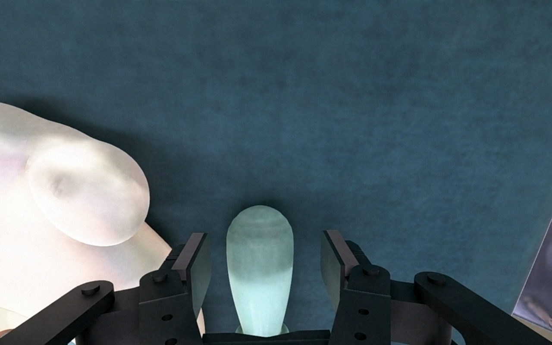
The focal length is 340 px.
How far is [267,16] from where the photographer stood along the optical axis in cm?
13.8

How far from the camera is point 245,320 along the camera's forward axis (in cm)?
15.7

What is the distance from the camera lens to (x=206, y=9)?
0.14 meters

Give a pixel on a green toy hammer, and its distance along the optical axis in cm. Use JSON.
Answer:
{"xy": [253, 265], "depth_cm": 14.7}

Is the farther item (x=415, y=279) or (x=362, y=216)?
(x=362, y=216)

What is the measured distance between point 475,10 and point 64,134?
0.17 meters

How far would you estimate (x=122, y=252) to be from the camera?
0.468 ft

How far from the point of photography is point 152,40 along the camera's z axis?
139 mm

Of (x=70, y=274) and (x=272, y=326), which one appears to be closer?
(x=70, y=274)

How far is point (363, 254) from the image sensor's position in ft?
0.44

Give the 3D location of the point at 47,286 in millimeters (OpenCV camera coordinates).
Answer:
(-86, 43, 127)

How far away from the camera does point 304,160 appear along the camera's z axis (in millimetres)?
163

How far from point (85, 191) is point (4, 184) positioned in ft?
0.10

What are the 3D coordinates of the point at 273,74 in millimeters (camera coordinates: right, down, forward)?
(-1, -42, 147)

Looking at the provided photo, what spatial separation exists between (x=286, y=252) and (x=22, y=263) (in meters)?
0.10

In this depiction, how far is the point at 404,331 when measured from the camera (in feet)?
0.34

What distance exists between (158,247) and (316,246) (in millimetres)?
81

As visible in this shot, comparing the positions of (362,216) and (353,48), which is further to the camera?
(362,216)
